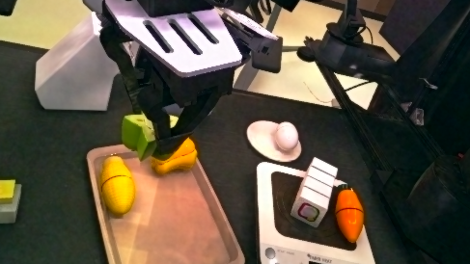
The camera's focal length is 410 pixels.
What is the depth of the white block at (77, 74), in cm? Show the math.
Real span: about 12.6 cm
Opposite edges: (76, 109), (79, 24)
Span in the image = sqrt((79 - 76)^2 + (109 - 24)^2) = 85 px
Distance = focal length * real span / span in the image = 410 * 12.6 / 85 = 60.8 cm
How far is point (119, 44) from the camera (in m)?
0.319
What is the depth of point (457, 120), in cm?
83.7
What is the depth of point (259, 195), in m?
0.545
